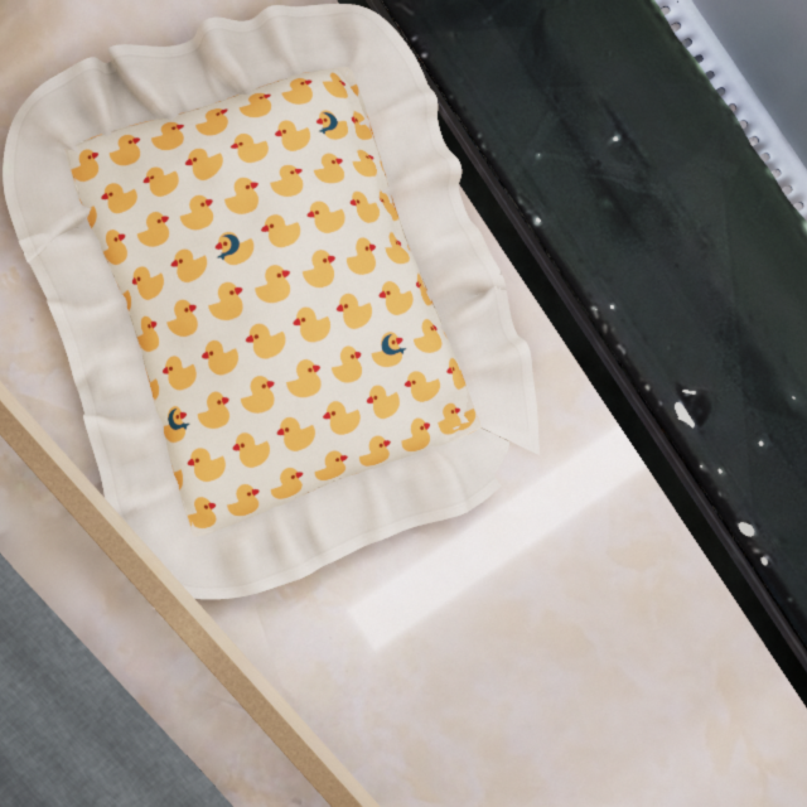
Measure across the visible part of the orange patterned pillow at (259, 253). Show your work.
Physical size ≈ 26.0 cm
Edges: (189, 41), (358, 548)
Size in the image = √((358 − 189)² + (548 − 41)²) = 534 px
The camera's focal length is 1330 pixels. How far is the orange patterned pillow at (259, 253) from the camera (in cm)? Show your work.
Depth = focal length × physical size ÷ size in the image = 1330 × 26.0 ÷ 534 = 64.8 cm
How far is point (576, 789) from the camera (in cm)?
64.3
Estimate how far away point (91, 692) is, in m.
0.568
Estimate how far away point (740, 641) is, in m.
0.653
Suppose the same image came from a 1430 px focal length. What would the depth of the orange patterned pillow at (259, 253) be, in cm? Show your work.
Depth = focal length × physical size ÷ size in the image = 1430 × 26.0 ÷ 534 = 69.6 cm
